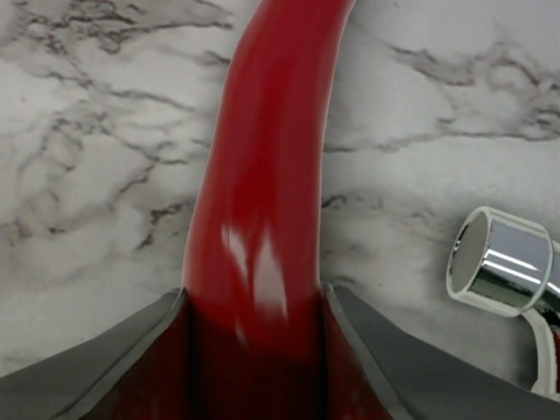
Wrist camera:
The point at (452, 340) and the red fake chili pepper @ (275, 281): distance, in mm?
59 millimetres.
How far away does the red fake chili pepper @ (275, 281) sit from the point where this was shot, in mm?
97 millimetres.
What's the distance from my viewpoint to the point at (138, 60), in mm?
132 millimetres.
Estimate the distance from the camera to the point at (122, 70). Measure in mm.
132 millimetres.
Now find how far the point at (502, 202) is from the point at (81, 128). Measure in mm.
105 millimetres.
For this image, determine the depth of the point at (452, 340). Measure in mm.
132 millimetres.
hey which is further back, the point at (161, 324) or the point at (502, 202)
The point at (502, 202).
